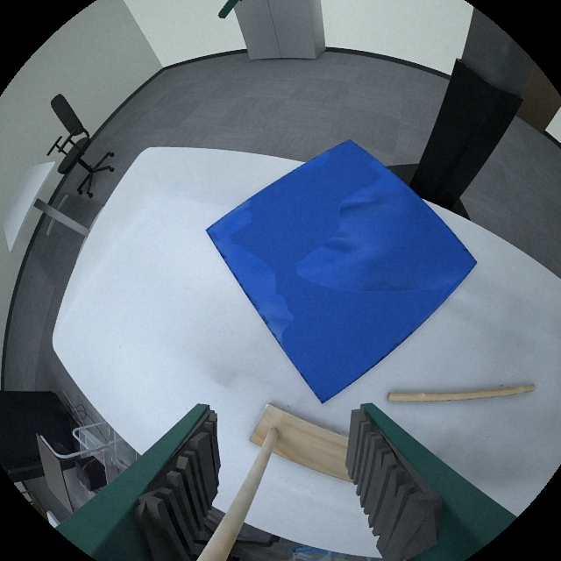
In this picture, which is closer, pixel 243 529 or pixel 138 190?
pixel 138 190

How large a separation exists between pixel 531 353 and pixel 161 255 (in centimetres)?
85.4

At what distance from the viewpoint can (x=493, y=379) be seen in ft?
0.911

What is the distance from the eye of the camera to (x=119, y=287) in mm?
469

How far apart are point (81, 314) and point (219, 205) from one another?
1.653 ft

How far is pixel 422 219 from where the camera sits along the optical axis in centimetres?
38.4

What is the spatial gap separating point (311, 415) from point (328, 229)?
1.070 feet

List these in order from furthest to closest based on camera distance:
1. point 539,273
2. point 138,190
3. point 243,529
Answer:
1. point 243,529
2. point 138,190
3. point 539,273

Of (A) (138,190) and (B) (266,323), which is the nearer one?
(B) (266,323)

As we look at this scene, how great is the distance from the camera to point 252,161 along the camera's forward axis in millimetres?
495

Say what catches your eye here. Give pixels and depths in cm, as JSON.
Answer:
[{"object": "wooden rod", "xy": [506, 392], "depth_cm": 24.9}, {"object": "light wooden rack", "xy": [284, 431], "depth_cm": 31.9}, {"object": "blue square cloth", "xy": [394, 259], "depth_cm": 37.5}]

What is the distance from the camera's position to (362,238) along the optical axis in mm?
395

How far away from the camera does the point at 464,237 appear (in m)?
0.361

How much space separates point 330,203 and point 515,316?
0.467 m

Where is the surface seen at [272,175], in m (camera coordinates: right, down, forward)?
(-0.018, -0.230, 0.472)

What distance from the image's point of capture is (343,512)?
26.2 cm

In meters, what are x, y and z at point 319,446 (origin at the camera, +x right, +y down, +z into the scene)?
(0.063, 0.268, 0.302)

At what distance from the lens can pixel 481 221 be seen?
1062mm
